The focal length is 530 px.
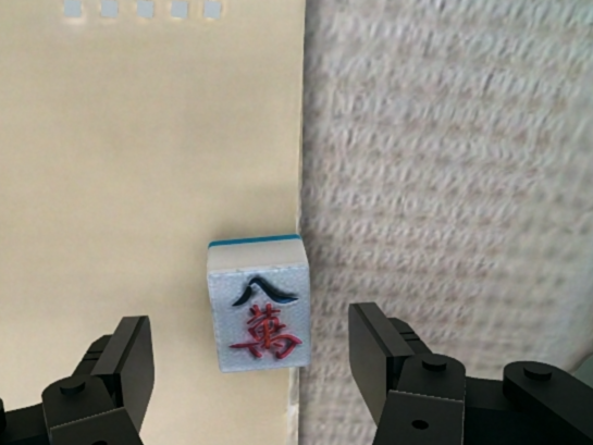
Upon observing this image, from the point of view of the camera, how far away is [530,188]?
199 millimetres

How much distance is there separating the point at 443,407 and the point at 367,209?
4.43 inches

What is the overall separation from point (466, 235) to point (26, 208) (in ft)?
0.51

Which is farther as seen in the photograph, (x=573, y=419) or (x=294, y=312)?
(x=294, y=312)

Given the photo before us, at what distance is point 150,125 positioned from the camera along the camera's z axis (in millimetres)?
159

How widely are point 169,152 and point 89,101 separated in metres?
0.03

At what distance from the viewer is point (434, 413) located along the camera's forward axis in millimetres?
86

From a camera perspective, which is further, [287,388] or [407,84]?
[287,388]

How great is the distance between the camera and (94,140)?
0.16m

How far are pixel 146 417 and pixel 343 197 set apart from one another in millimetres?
120

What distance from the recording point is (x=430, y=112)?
7.11 inches

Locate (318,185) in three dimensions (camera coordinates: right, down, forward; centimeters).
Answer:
(0.7, -1.3, 18.8)

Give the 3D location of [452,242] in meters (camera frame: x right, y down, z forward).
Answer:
(0.058, 0.007, 0.206)

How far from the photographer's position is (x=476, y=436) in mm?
108

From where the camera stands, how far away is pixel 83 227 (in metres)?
0.17

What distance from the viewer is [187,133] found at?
0.529 feet

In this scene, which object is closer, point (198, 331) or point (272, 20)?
point (272, 20)
